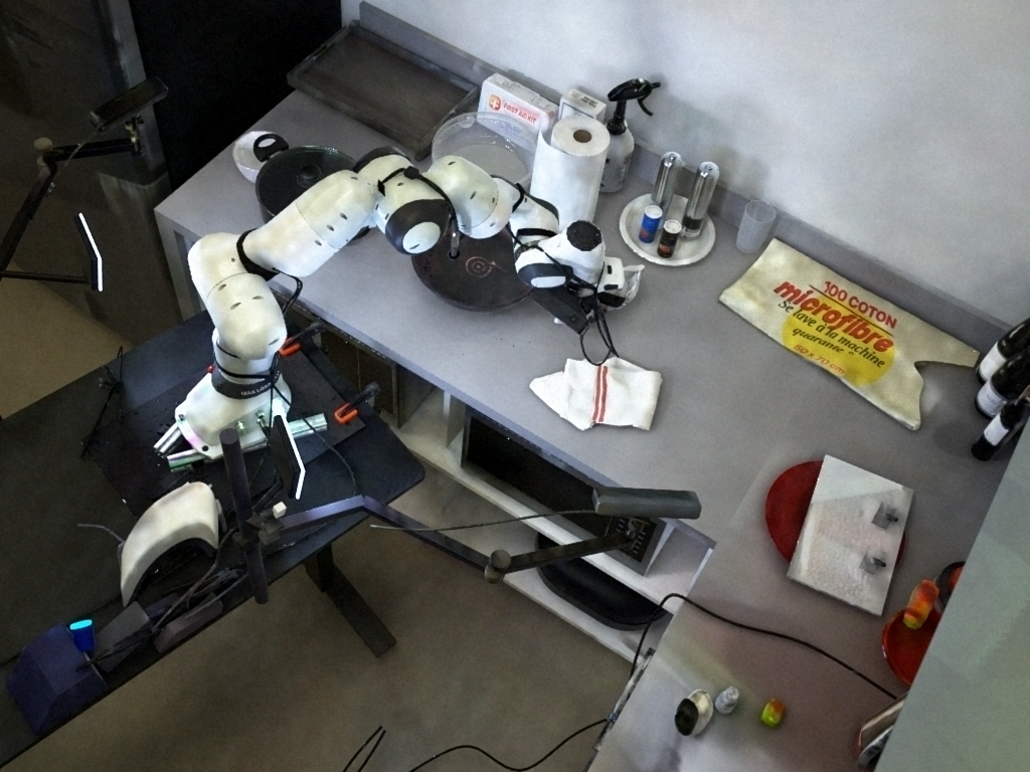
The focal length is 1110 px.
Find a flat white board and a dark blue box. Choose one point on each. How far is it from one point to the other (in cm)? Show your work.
Flat white board: pixel (843, 544), depth ≈ 218.3 cm
Dark blue box: pixel (51, 685), depth ≈ 179.9 cm
Difference in the image plane ≈ 141.1 cm
Depth difference = 218.3 − 179.9 = 38.4 cm
Straight-line distance = √(difference in the image plane² + depth difference²) = √(141.1² + 38.4²) = 146.2 cm
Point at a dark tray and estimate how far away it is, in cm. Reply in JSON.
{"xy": [428, 101], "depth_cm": 282.6}
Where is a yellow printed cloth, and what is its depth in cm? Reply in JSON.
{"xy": [883, 339], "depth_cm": 248.9}
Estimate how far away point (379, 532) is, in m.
3.153
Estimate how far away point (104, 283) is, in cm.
314.4
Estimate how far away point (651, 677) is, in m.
2.033
